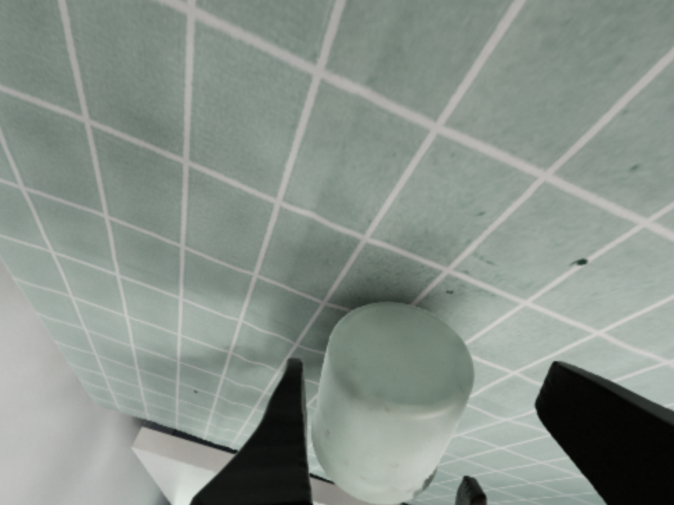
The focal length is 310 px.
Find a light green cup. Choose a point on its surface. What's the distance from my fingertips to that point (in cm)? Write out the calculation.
Where the fingertips would meet: at (420, 370), depth ≈ 12.0 cm
Light green cup: at (386, 446), depth ≈ 12.4 cm
Forward = object depth − fingertip depth = 12.4 − 12.0 = 0.4 cm
Right of the fingertips ≈ -1.2 cm
Down from the fingertips ≈ 3.1 cm
Distance = √(forward² + right² + down²) = √(0.4² + (-1.2)² + 3.1²) = 3.3 cm
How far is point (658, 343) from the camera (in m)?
0.140
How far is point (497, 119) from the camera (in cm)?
9.1
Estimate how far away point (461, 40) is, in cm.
8.0
